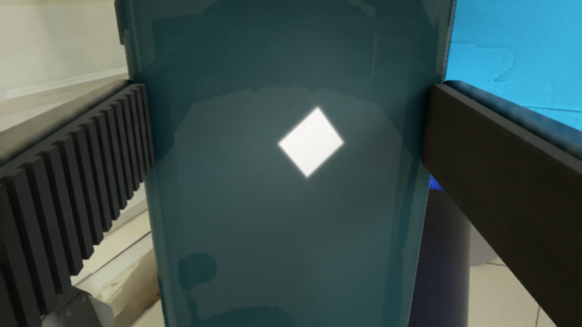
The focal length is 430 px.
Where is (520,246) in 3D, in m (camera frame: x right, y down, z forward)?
(0.034, 0.012, 0.063)

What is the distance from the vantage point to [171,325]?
0.421 feet

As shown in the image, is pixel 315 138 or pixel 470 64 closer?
pixel 315 138

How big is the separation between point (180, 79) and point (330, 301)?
0.247 feet

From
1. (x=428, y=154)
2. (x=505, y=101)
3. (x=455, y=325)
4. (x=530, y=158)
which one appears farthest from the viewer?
(x=455, y=325)

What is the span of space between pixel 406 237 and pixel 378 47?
53 millimetres

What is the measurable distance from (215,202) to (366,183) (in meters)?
0.039

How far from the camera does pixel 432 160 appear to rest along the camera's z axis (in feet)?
0.327

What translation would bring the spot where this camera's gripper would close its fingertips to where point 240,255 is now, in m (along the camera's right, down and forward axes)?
(-0.013, 0.038, 0.007)

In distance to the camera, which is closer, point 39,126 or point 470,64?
point 39,126

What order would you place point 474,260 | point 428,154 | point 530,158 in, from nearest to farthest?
point 530,158 < point 428,154 < point 474,260

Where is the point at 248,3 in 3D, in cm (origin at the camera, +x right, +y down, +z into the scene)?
(-0.9, -3.5, 9.2)

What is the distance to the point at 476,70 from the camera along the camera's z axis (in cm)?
33.4

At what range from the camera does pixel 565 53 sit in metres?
0.308

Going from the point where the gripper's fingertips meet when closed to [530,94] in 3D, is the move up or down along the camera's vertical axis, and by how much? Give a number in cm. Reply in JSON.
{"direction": "up", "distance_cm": 4.0}

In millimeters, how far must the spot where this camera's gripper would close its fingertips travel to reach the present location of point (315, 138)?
11

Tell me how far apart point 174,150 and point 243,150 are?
0.056 feet

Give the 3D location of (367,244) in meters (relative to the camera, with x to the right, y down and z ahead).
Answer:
(0.021, 0.022, 0.118)

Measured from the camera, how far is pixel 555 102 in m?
0.321

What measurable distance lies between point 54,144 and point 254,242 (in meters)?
0.066

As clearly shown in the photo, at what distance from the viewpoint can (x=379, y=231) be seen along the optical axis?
0.380 ft

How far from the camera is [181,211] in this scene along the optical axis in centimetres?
11.2

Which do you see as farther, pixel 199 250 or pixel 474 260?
pixel 474 260

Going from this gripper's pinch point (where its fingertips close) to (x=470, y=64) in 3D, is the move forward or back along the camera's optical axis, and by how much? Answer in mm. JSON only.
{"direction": "forward", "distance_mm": 224}

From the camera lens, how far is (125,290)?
0.992 meters

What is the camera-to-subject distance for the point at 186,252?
0.117m
